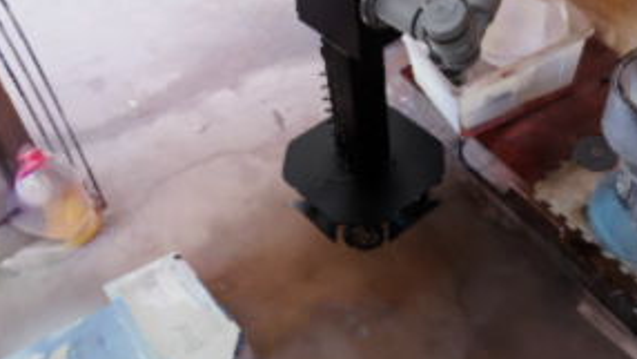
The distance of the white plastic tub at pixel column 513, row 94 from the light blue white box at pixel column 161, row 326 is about 136 cm.
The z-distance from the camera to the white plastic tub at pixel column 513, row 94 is 221 cm.
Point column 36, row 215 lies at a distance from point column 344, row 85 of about 116 cm.
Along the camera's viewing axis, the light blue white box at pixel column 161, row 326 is 215 cm out.
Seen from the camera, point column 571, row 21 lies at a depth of 220 cm.
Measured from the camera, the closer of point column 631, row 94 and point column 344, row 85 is point column 631, row 94.
